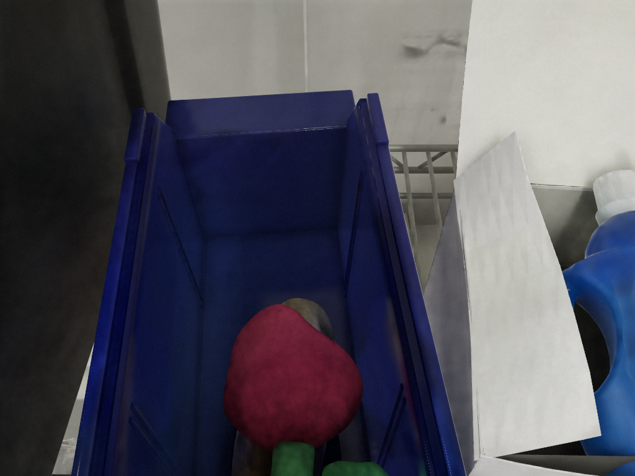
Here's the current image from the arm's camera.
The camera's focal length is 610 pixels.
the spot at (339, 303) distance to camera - 0.399 m
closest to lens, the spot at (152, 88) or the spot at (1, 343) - The spot at (1, 343)
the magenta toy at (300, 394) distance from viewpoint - 0.257 m
